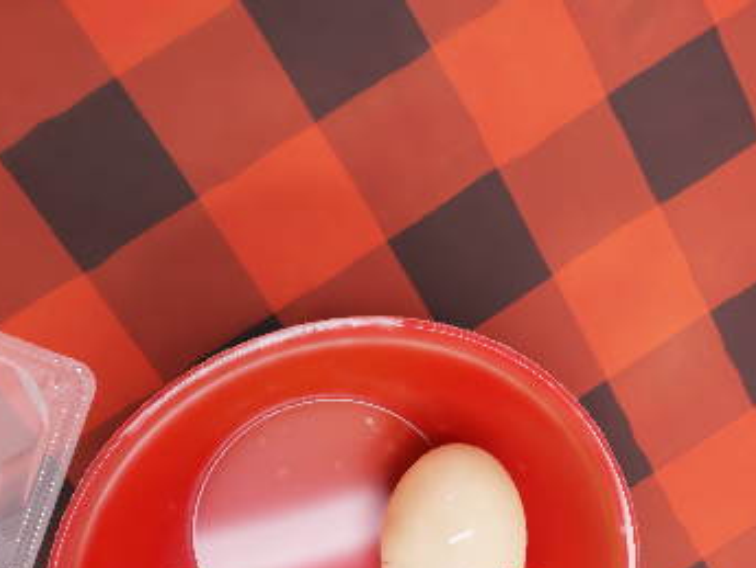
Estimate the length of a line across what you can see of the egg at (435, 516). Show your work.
Physical size ≈ 4.0 cm
Opposite edges: (386, 516), (523, 516)
Apparent size = 523 − 386 = 137 px
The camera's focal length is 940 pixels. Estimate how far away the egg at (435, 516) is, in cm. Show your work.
Depth = focal length × physical size ÷ apparent size = 940 × 4.0 ÷ 137 = 27.4 cm
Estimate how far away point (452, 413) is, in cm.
29.8
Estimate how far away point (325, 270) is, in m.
0.29
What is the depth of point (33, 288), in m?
0.27
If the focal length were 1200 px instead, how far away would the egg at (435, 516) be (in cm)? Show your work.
Depth = focal length × physical size ÷ apparent size = 1200 × 4.0 ÷ 137 = 35.0 cm
